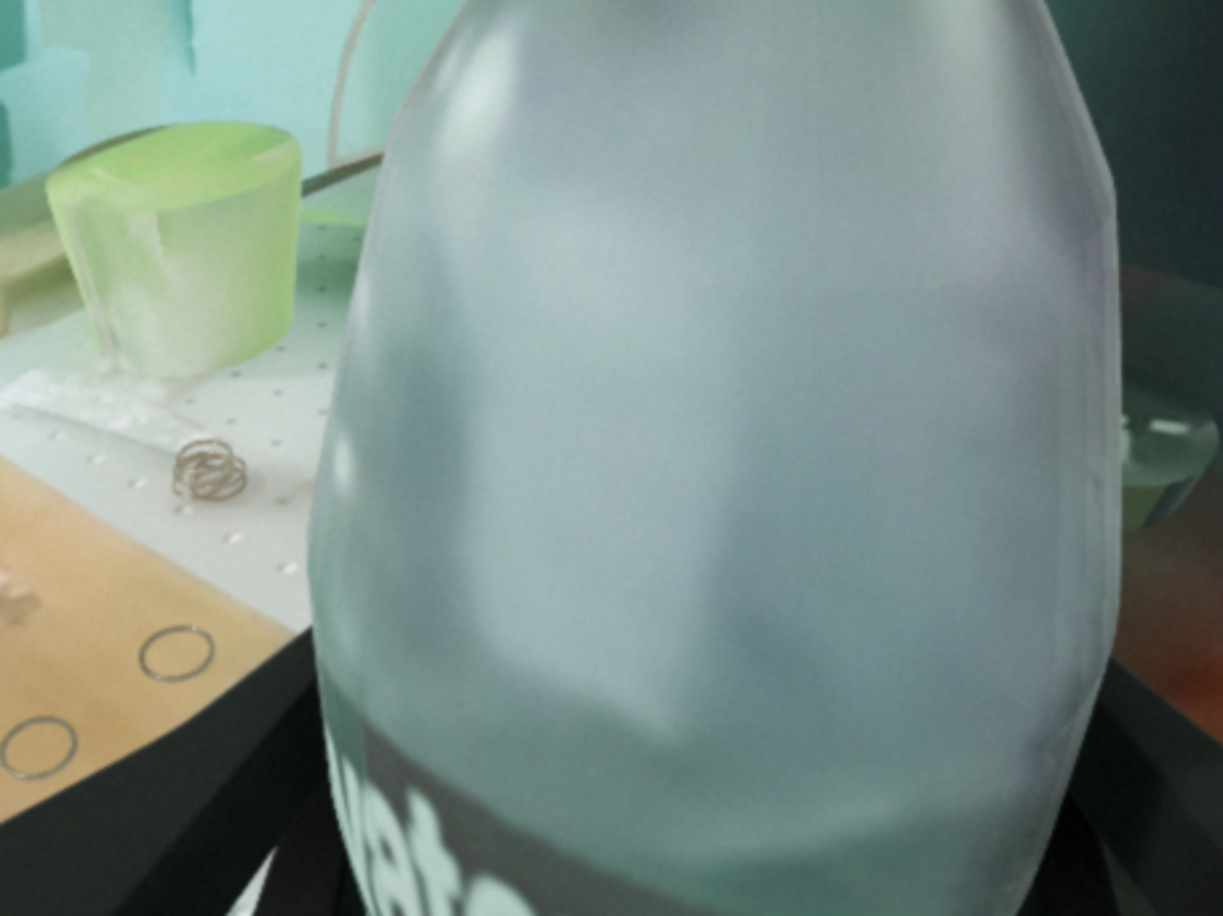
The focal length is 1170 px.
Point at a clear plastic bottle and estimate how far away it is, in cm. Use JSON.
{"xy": [612, 252], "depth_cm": 5.3}
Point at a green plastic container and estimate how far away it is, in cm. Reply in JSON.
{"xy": [204, 209], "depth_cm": 39.2}
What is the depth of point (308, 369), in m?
0.438
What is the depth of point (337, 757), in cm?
7.8
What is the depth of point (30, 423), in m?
0.391
